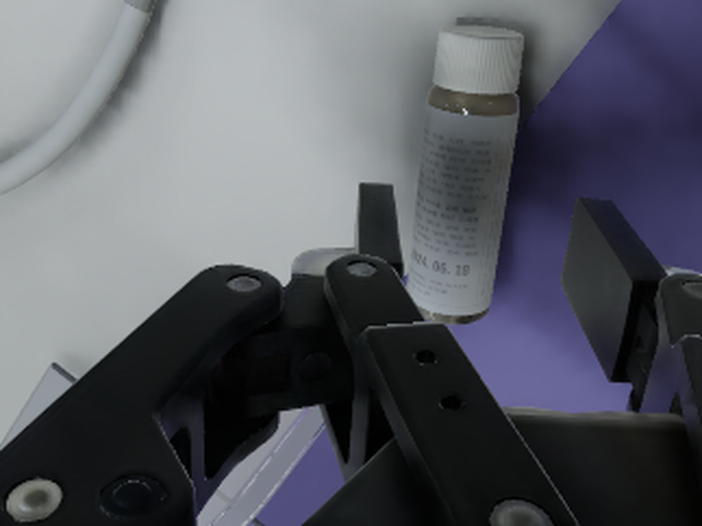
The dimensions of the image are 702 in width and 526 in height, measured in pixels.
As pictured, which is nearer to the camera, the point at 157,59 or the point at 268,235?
the point at 157,59

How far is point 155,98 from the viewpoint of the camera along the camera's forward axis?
0.701ft

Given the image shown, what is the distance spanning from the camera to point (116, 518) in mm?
78

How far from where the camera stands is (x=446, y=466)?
8.1cm

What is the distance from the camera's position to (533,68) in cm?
21.0

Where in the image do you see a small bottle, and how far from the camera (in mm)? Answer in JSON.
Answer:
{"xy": [461, 118], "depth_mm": 193}

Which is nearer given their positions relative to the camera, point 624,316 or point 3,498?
point 3,498

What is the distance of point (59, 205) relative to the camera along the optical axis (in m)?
0.228

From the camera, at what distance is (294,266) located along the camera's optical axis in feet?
0.446

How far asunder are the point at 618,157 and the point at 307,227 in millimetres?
90

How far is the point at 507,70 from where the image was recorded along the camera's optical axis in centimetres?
19.0

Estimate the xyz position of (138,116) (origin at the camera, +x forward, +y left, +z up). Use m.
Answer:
(0.216, 0.059, 0.041)

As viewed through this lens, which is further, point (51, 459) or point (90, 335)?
point (90, 335)

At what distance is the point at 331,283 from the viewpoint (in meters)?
0.121

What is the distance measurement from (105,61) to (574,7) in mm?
121

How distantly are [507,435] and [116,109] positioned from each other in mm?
165

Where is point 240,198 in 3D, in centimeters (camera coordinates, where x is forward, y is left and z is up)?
(22.7, 3.2, 1.9)

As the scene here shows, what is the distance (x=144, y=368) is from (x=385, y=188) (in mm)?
77
